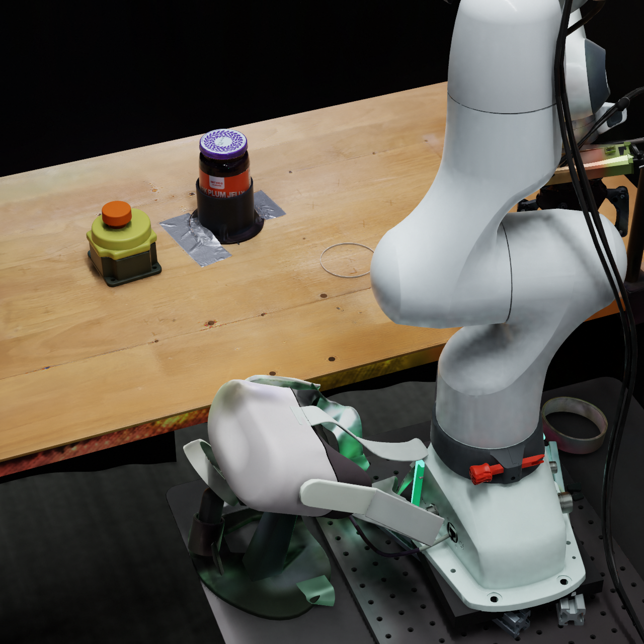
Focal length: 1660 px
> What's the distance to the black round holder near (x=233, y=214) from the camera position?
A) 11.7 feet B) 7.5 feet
B) 7.5 feet
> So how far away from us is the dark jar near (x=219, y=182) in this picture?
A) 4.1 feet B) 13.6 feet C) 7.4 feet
C) 7.4 feet
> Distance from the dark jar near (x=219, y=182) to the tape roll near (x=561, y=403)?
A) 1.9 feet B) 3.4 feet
A) 1.9 feet
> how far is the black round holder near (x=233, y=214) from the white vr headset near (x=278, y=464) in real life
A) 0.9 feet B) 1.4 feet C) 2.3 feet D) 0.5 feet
C) 2.3 feet
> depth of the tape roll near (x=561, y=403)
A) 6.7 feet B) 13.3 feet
A) 6.7 feet
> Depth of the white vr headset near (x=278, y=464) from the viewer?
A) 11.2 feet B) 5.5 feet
B) 5.5 feet
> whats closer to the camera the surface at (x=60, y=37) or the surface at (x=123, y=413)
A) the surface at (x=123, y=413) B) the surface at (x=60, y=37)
A) the surface at (x=123, y=413)
